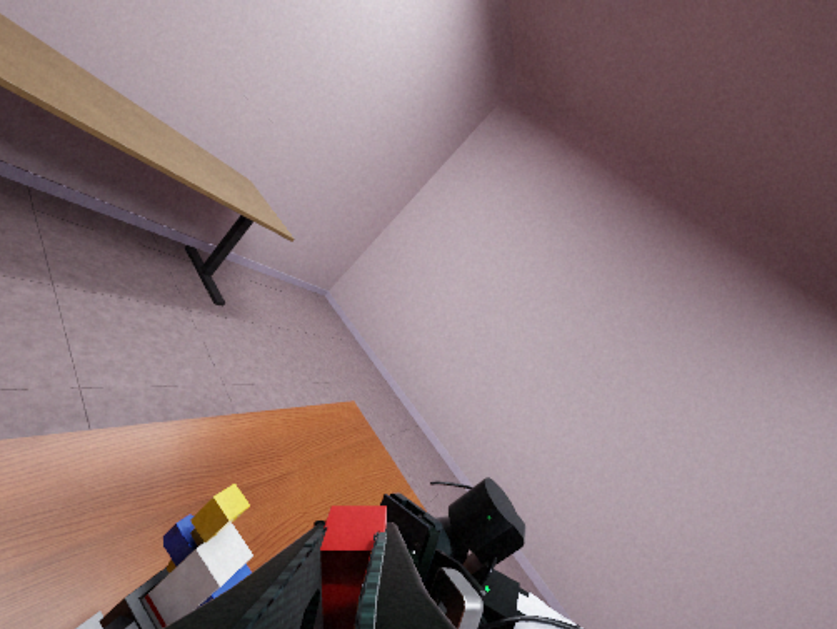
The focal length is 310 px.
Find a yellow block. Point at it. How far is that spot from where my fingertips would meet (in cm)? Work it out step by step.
Where the fingertips would meet: at (357, 547), depth ≈ 7.8 cm
Yellow block: at (220, 514), depth ≈ 17.0 cm
Ahead = object depth - fingertip depth = 17.0 - 7.8 = 9.2 cm
Right of the fingertips ≈ -8.8 cm
Down from the fingertips ≈ 4.5 cm
Distance = √(ahead² + right² + down²) = √(9.2² + (-8.8)² + 4.5²) = 13.5 cm
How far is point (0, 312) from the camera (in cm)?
119.7
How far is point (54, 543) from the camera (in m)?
0.379
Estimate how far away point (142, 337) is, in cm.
158.2
